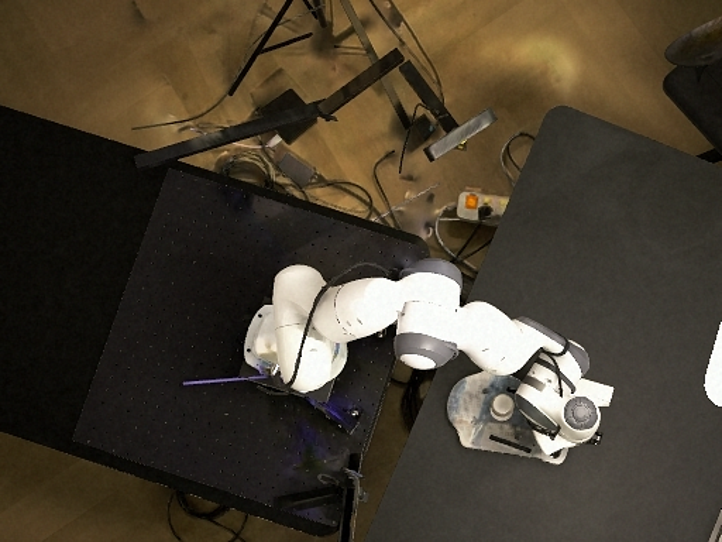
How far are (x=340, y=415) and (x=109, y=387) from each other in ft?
1.711

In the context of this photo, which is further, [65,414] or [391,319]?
[65,414]

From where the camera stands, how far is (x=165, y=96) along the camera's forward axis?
5.287 meters

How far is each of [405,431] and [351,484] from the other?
2.735 ft

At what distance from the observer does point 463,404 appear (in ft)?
14.216

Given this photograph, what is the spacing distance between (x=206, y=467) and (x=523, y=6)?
166.1 cm

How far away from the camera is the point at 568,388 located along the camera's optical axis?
403.0cm

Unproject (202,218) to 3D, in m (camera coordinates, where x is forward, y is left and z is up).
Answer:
(4.458, 0.358, 0.119)

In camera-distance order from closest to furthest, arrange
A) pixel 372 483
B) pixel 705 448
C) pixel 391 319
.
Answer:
pixel 391 319
pixel 705 448
pixel 372 483

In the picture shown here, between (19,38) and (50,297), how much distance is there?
1143 millimetres

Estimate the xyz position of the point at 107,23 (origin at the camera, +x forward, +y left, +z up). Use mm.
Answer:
(5334, 683, 667)

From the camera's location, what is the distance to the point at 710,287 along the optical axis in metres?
4.370

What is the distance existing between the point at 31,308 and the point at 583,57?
167.9cm

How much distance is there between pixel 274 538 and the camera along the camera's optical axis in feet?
16.581

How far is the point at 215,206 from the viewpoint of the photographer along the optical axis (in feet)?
14.639

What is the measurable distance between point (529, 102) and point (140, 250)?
128.5 centimetres

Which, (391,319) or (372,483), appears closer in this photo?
(391,319)

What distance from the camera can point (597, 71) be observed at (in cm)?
523.3

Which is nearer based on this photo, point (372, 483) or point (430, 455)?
point (430, 455)

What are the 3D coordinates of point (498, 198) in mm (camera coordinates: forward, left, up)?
(5146, -358, 189)

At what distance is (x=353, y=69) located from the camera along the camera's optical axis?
527.2 centimetres

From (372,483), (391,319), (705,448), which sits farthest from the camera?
(372,483)

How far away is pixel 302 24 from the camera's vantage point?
5303mm
